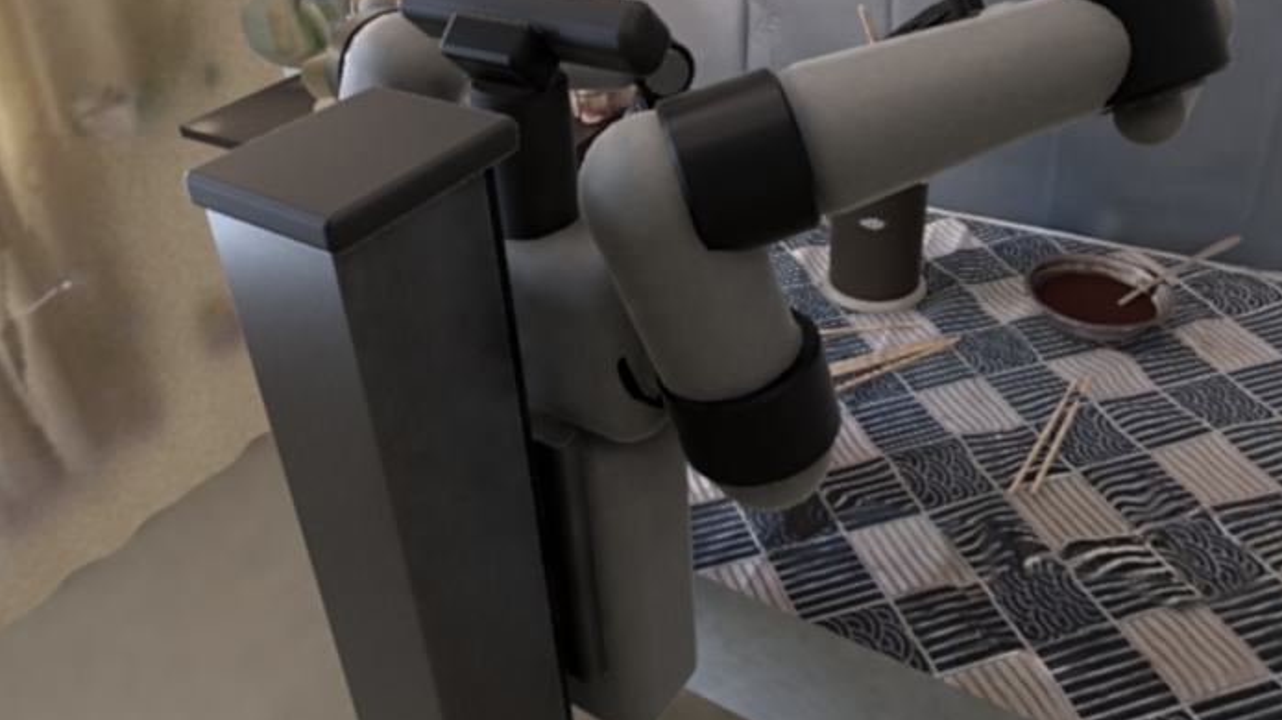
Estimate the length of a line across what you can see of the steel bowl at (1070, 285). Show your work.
Real size ≈ 15.3 cm
Opposite edges: (1027, 296), (1176, 296)
Size in pixels = 1176 − 1027 = 149 px
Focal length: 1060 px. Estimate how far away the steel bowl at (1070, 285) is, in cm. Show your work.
Depth = focal length × real size ÷ size in pixels = 1060 × 15.3 ÷ 149 = 108.8 cm
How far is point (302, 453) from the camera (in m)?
0.575
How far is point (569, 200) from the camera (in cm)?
63.5
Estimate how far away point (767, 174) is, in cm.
49.8
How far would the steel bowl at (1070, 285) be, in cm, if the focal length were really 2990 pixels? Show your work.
Depth = focal length × real size ÷ size in pixels = 2990 × 15.3 ÷ 149 = 307.0 cm
